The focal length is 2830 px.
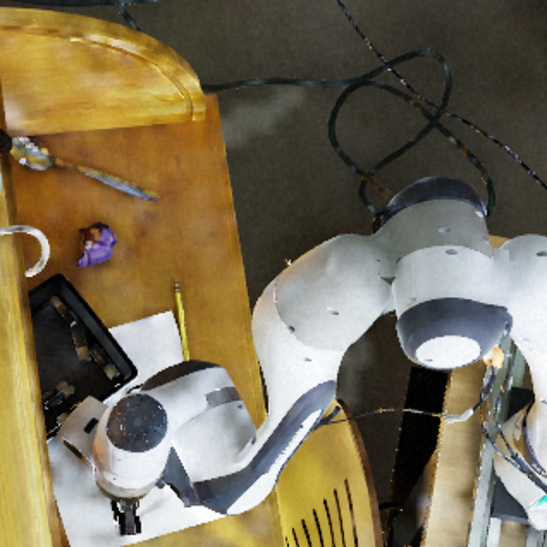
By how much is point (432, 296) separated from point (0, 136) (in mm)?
599

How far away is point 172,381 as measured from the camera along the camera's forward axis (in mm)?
3268

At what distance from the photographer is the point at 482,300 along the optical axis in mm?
3000

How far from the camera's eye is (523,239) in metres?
3.063

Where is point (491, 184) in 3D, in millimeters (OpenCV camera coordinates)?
(352, -144, 4575)

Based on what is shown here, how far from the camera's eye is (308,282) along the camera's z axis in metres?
3.043

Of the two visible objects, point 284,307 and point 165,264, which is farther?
point 165,264

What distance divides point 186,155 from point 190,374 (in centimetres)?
53.8

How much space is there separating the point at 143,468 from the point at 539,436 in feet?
1.496

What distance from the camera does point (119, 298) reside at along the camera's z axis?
3.660m

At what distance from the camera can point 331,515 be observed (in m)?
3.679

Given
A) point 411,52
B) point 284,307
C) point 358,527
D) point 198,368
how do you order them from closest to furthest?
point 284,307 → point 198,368 → point 358,527 → point 411,52

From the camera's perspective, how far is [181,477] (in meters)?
3.371

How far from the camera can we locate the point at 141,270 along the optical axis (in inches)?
144.69

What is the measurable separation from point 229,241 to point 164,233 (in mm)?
86

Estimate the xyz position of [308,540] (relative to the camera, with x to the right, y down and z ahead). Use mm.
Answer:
(47, 356, 3761)

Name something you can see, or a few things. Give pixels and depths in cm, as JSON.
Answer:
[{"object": "black square tray", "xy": [86, 382], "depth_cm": 360.9}, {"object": "metal spoon", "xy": [26, 148], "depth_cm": 370.1}]

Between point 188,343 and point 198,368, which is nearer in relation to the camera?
point 198,368
